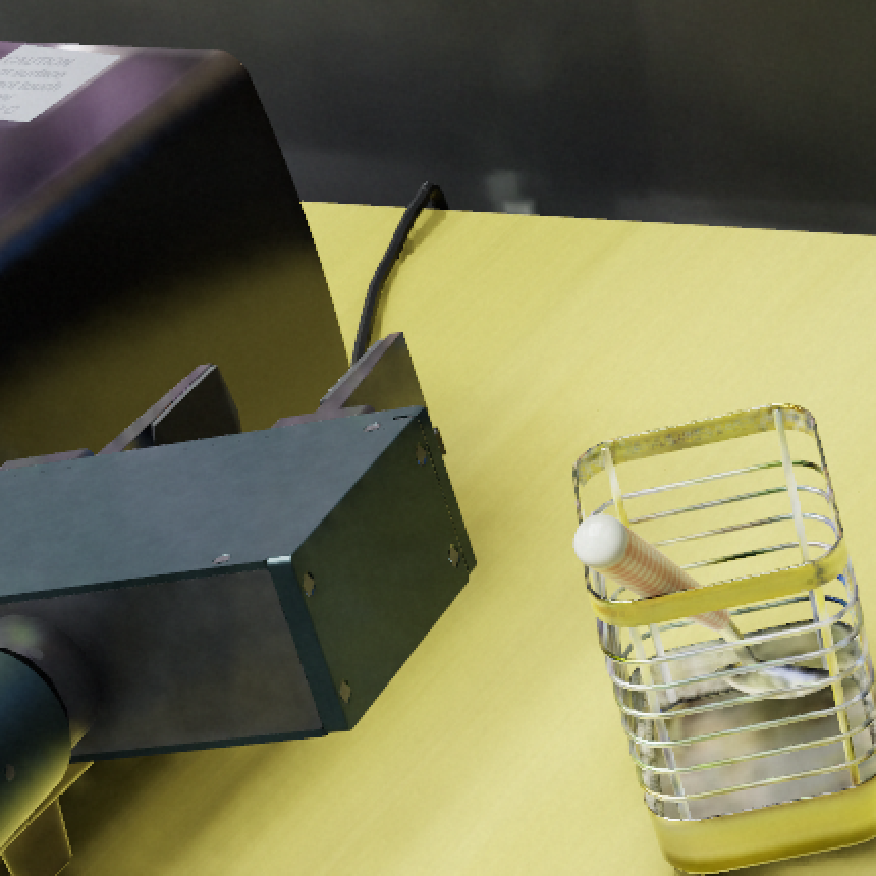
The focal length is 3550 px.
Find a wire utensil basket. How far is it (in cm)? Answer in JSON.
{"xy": [811, 752], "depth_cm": 109.6}
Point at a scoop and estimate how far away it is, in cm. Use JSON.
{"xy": [620, 551], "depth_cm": 98.1}
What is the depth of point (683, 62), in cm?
146.9
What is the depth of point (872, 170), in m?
1.415
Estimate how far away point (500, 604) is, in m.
1.229
